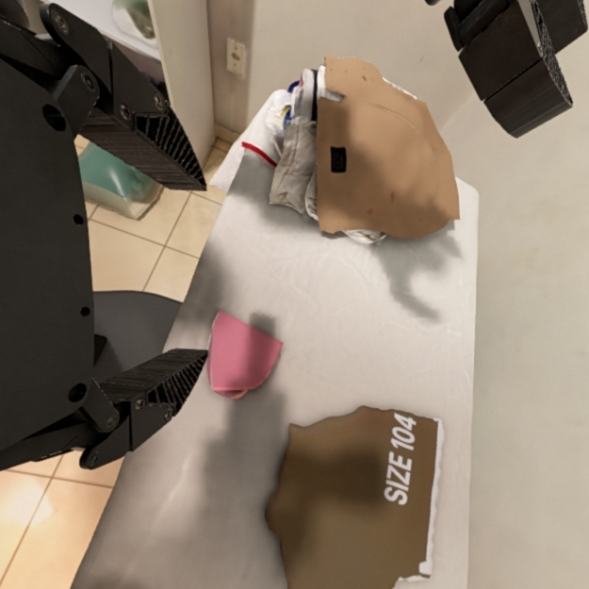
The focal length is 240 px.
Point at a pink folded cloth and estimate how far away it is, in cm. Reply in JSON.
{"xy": [237, 359], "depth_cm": 29.1}
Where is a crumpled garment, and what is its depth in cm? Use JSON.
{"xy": [304, 154], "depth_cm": 34.3}
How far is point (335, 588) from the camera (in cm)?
26.4
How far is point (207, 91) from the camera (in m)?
1.214
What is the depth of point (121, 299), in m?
0.921
